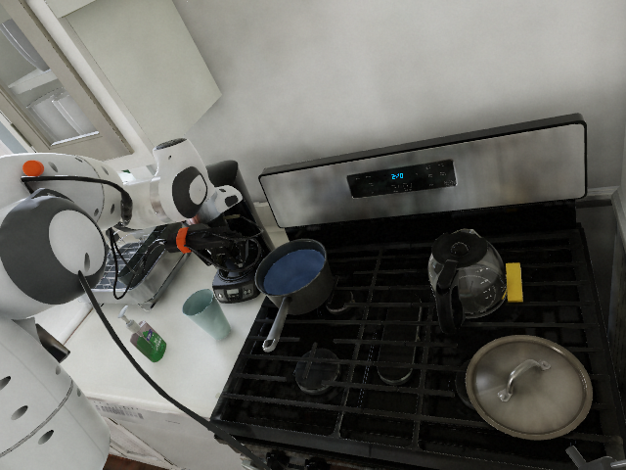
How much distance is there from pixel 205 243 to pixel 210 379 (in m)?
0.39

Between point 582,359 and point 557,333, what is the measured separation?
71mm

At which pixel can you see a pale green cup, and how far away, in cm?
(212, 324), 108.9 cm

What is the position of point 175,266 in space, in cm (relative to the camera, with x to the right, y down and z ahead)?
(-45.8, 10.6, 141.7)

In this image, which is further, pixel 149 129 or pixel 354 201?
pixel 354 201

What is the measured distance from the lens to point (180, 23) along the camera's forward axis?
103.1 cm

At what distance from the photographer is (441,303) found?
78.3 centimetres

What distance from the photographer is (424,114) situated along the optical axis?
101.7cm

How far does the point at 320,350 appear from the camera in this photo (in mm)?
990

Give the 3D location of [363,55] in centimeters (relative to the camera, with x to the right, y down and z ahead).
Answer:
(11.5, -40.8, 96.4)

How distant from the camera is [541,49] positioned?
2.781 ft

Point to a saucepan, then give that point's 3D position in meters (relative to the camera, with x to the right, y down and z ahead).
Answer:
(295, 302), at (-0.040, 0.158, 1.001)

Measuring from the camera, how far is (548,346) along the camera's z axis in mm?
760

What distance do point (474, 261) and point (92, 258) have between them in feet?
2.09

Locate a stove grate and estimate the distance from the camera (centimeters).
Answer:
(603, 375), 69.2 centimeters

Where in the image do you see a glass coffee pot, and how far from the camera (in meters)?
(476, 300), 0.816 meters

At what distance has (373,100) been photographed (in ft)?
3.39

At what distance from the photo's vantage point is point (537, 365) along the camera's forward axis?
2.307 feet

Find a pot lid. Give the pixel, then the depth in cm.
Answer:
[553,384], 69.8 cm

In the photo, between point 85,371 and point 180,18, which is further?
point 85,371

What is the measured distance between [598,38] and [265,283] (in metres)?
0.87

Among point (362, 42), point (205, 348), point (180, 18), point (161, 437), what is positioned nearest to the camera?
point (362, 42)
